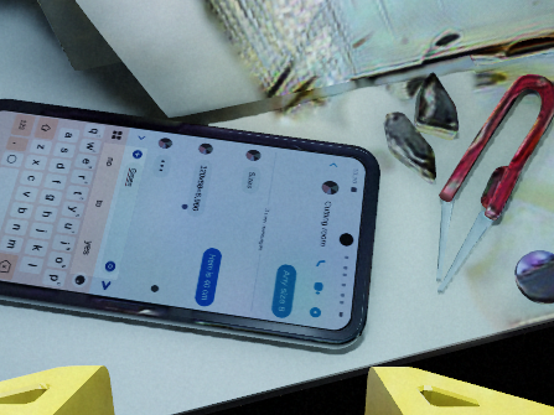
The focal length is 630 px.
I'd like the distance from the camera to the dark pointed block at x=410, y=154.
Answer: 250 mm
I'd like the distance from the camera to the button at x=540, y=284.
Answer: 237 mm
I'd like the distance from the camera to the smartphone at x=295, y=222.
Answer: 236 mm
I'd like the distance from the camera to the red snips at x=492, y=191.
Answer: 245 mm
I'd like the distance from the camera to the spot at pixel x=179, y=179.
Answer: 241 mm
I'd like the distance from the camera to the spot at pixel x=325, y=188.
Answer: 241 mm
